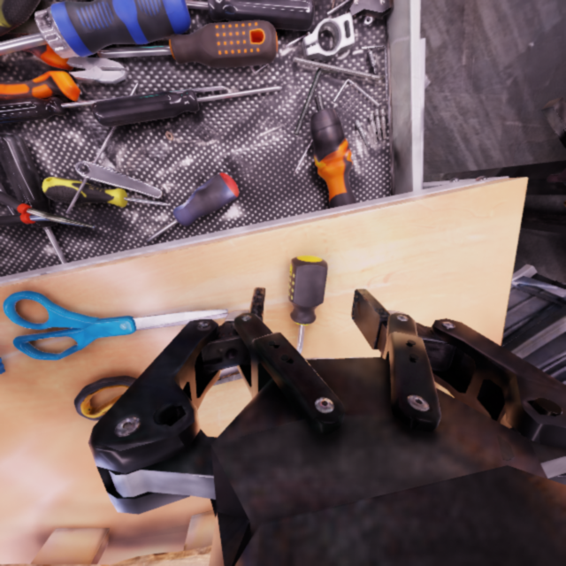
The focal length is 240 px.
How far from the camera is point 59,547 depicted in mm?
305

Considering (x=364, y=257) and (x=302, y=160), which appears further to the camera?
(x=302, y=160)

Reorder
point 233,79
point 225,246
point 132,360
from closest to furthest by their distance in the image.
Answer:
point 225,246 < point 132,360 < point 233,79

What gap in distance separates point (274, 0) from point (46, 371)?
0.42m

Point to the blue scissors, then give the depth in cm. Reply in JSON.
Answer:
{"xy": [58, 317], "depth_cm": 21.2}

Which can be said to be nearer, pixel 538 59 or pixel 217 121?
pixel 217 121

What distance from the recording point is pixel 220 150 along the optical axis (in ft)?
0.95

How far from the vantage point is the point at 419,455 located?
5.6 centimetres

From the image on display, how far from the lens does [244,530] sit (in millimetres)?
43

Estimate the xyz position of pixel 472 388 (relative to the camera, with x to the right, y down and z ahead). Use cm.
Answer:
(7.6, 4.2, 9.6)

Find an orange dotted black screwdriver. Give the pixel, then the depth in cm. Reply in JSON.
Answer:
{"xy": [252, 34], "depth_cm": 23.5}

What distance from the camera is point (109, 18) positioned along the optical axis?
0.21 m

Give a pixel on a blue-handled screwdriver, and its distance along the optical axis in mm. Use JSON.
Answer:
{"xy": [103, 30], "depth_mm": 220}

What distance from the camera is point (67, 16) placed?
20.9cm

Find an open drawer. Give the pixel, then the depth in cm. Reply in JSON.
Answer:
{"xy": [411, 83], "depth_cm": 24.4}

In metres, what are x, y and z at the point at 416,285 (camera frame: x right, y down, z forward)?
(0.131, 0.002, 0.237)

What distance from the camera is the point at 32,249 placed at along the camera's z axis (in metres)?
0.31

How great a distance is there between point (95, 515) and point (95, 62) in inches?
21.25

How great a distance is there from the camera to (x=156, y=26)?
0.22 meters

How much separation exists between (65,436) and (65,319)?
15.8 cm

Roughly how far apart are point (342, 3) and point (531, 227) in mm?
1233
